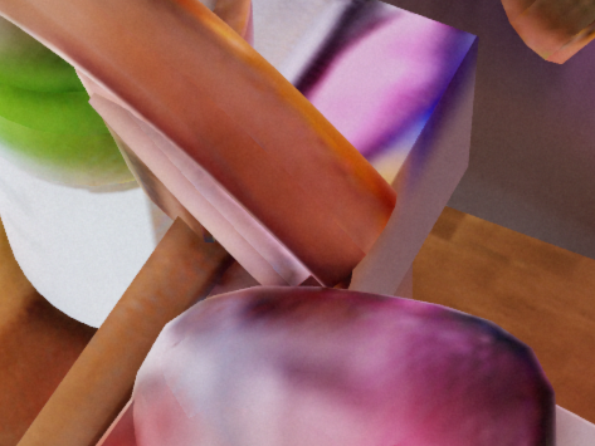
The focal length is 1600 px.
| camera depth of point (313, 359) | 28 centimeters. |
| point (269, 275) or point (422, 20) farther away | Point (422, 20). |
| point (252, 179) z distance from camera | 30 centimeters. |
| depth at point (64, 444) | 32 centimeters. |
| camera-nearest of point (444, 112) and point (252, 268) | Point (252, 268). |
